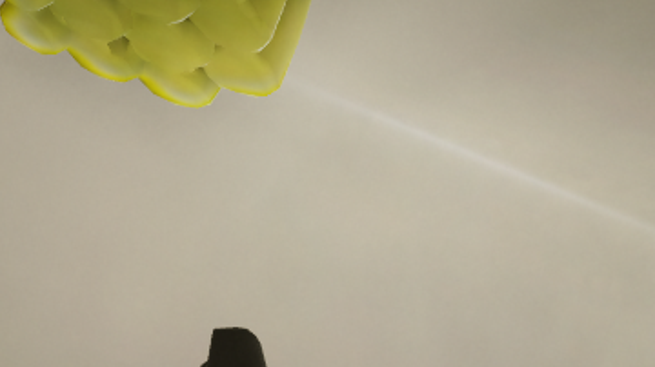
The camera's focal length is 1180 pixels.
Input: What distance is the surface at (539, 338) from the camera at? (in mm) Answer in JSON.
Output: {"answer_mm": 249}
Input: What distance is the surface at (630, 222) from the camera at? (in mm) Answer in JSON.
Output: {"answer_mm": 254}
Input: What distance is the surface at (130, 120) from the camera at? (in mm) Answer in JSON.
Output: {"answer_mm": 214}
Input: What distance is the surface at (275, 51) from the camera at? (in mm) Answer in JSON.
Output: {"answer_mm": 164}
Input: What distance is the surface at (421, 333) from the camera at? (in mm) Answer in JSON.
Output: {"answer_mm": 237}
